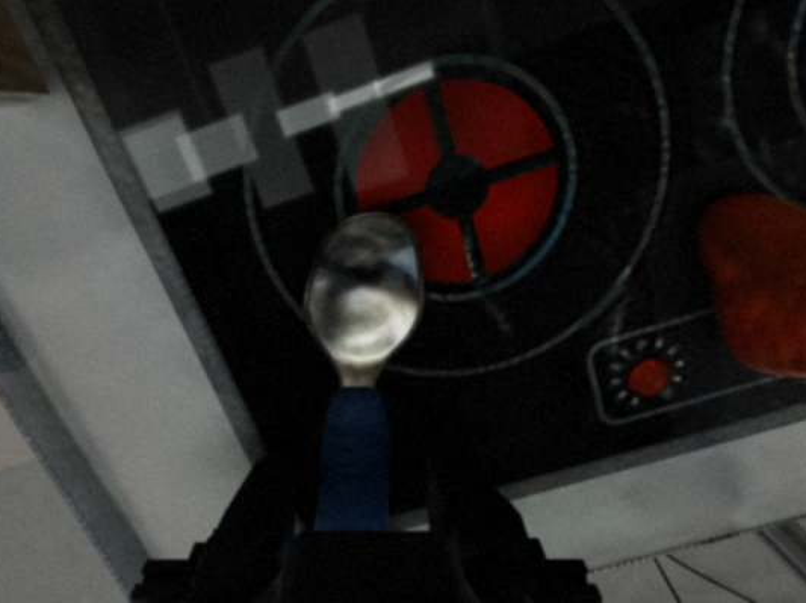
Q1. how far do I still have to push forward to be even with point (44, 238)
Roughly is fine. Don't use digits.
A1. one centimetre

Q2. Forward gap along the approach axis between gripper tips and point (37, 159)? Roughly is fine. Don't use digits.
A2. one centimetre

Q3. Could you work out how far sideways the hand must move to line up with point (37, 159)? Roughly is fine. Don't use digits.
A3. eight centimetres left

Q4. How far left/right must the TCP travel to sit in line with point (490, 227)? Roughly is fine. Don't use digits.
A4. three centimetres right

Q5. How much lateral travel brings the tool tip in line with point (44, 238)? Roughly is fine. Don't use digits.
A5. nine centimetres left

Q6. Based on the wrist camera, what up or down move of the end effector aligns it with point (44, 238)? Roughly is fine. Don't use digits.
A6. seven centimetres up

